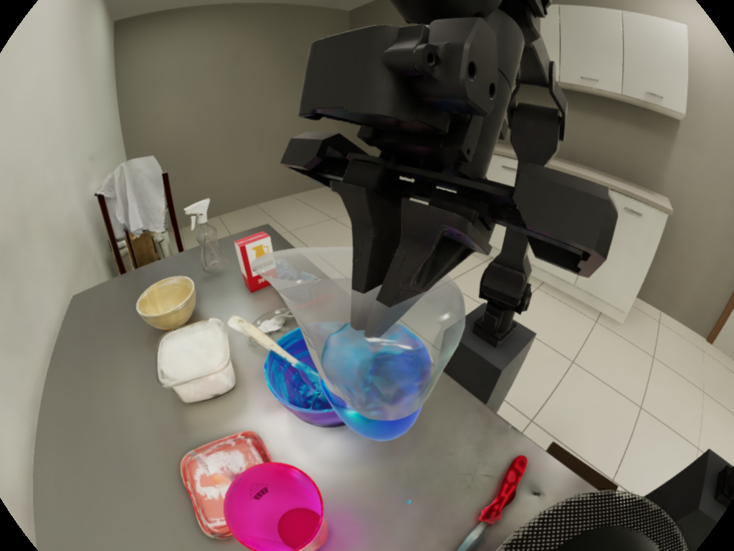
The pink plastic cup at column 267, row 497 is at a depth of 23.8 centimeters.
From the lens, the clear spray bottle at column 213, row 255 is about 72.6 centimeters away.
From the camera's viewpoint, the farther of the beige bowl at column 174, row 303 and the piping bag at column 374, row 381 is the beige bowl.
The scene depth at the black mesh disc at column 570, row 542 is 14.4 centimeters.
The actual distance between point column 265, row 404 and the pink plastic cup at column 267, row 497 is close to 18.3 centimeters.
From the viewpoint of this photo, point column 216, row 285 is 69.1 centimeters away.
